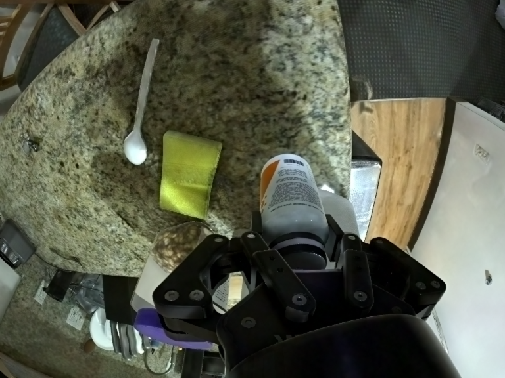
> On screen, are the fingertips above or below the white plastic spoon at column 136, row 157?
The fingertips appear below the white plastic spoon at column 136, row 157 in the photo.
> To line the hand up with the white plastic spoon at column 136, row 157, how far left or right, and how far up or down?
Correction is 18.5 centimetres to the left and 3.9 centimetres up.
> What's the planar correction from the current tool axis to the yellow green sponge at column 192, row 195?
Aligning the claw with the yellow green sponge at column 192, row 195 in gripper coordinates takes 11.2 centimetres to the left and 1.5 centimetres down.
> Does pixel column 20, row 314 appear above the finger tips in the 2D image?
No.
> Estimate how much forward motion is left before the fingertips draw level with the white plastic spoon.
Estimated 9.4 centimetres.
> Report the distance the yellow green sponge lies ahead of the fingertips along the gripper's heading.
About 10.1 centimetres.
